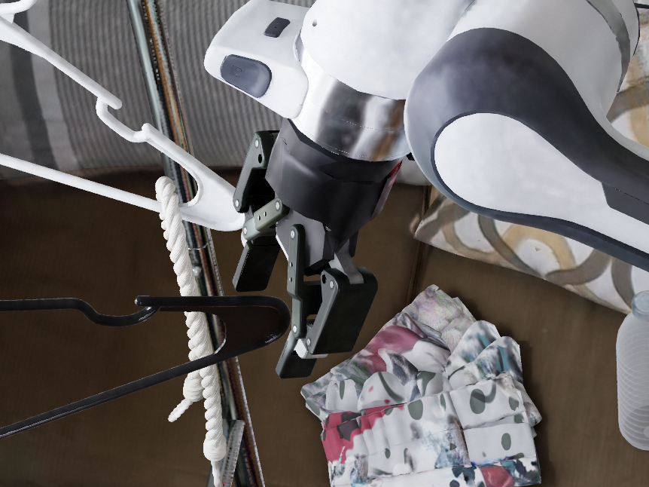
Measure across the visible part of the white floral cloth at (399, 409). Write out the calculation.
Actual size ~ 20.9 cm
Endpoints: (321, 433), (522, 373)
Size in the image = sqrt((522 - 321)**2 + (433 - 373)**2) = 210 px
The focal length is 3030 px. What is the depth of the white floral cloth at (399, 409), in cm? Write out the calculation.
Depth = focal length * actual size / size in the image = 3030 * 20.9 / 210 = 301.6 cm
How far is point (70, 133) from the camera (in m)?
3.262
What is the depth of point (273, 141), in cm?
183.0
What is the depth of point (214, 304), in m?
1.825
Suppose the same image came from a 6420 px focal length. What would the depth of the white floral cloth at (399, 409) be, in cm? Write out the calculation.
Depth = focal length * actual size / size in the image = 6420 * 20.9 / 210 = 638.9 cm
